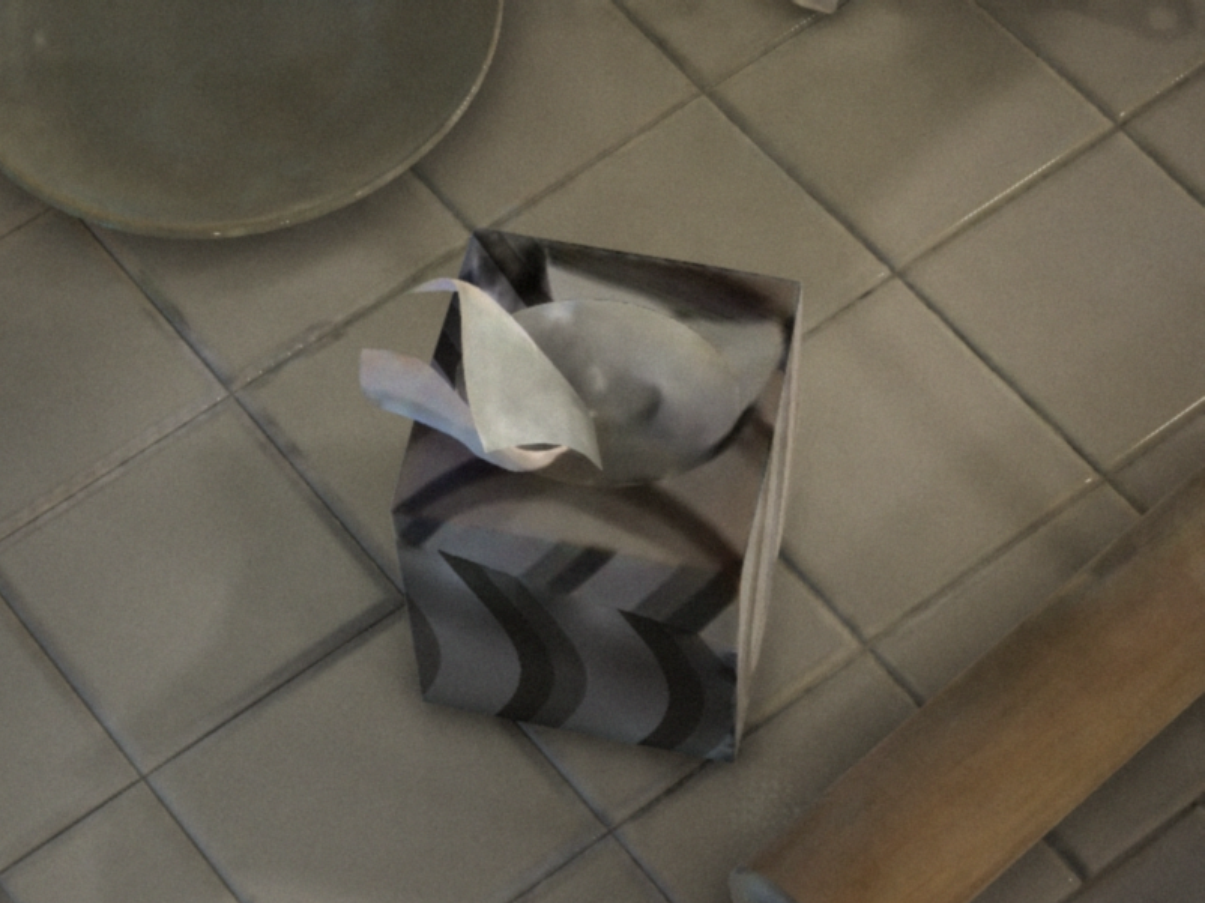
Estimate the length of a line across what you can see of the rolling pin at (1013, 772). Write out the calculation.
Real size ≈ 5.6 cm
Opposite edges: (942, 689), (1057, 823)
Apparent size = √((1057 - 942)² + (823 - 689)²) = 177 px
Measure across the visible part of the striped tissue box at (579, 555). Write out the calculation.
Real size ≈ 16.6 cm
Opposite edges: (546, 726), (638, 254)
Apparent size = √((638 - 546)² + (726 - 254)²) = 481 px
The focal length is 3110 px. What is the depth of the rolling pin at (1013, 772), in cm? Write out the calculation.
Depth = focal length · real size / apparent size = 3110 · 5.6 / 177 = 98.4 cm
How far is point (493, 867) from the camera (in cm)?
103.3
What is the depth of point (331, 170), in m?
1.167
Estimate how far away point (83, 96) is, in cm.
119.7
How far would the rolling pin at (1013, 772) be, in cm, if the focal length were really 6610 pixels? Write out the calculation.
Depth = focal length · real size / apparent size = 6610 · 5.6 / 177 = 209.1 cm
